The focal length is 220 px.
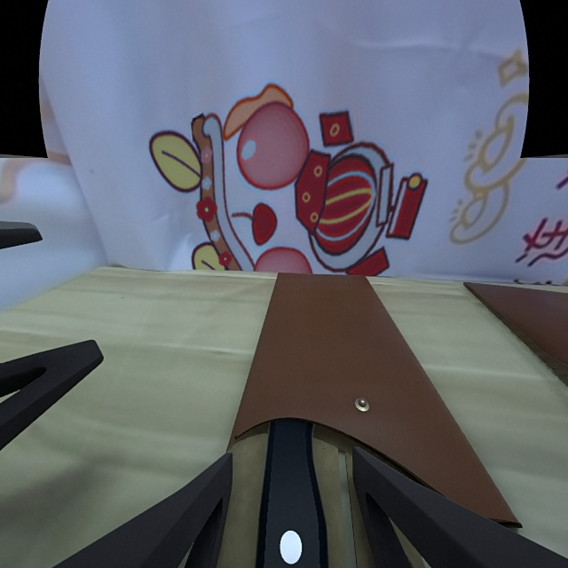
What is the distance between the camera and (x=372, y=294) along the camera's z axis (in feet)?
0.782

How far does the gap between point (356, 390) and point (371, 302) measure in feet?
0.380

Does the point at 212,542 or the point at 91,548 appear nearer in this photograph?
the point at 91,548

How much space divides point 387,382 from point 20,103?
15.6 centimetres

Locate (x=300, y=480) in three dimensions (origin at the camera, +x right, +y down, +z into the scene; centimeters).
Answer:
(0.7, 8.2, 9.0)

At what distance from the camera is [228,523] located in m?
0.084

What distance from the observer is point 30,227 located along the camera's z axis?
62mm

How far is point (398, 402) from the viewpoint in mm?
119

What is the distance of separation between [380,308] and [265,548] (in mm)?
184

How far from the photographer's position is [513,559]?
0.036 metres

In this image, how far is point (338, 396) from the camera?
4.77 inches

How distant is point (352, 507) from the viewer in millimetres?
88

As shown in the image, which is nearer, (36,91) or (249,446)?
(36,91)

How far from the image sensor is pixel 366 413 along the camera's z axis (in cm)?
11.3

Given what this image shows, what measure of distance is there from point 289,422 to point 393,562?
57 millimetres

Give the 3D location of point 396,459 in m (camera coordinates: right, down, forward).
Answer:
(0.049, 0.077, 0.094)

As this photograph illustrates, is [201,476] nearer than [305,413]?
Yes
